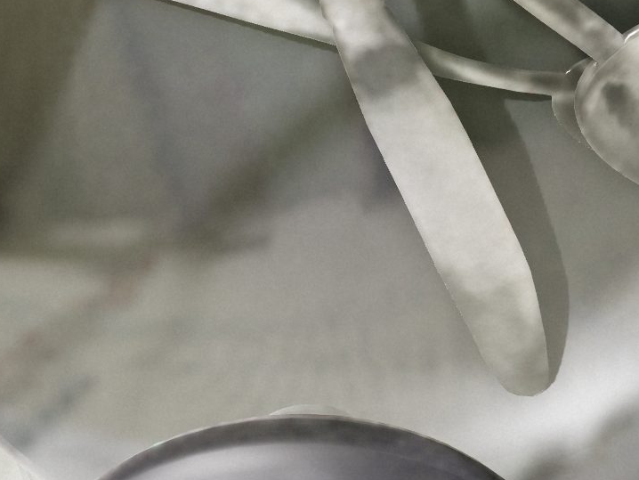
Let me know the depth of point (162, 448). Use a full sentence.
The camera sees point (162, 448) at a depth of 3.6 inches.
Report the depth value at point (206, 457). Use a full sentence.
Point (206, 457) appears at a camera distance of 3.5 inches.
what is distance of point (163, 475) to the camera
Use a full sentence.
Along the camera's viewing axis, point (163, 475) is 3.5 inches out.
